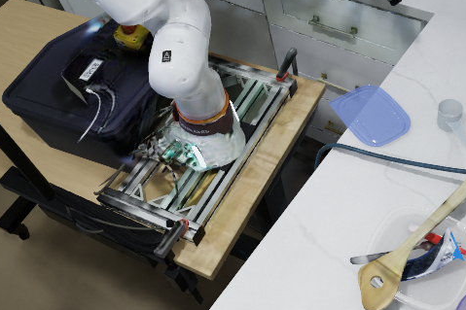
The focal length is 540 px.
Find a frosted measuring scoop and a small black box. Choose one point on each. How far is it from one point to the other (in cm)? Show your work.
Frosted measuring scoop: pixel (446, 121), depth ~ 105.5 cm
Small black box: pixel (95, 67), depth ~ 125.9 cm
Offset in the image plane ~ 76.0 cm
Depth offset = 125.9 - 105.5 = 20.4 cm
Straight-line distance = sqrt(offset in the image plane**2 + depth offset**2) = sqrt(76.0**2 + 20.4**2) = 78.7 cm
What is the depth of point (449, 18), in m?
1.291
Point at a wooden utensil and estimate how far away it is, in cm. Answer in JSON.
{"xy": [376, 300], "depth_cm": 83.0}
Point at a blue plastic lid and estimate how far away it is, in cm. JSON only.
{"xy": [367, 103], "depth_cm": 114.9}
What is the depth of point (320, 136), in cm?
208.2
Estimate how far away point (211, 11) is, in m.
1.925
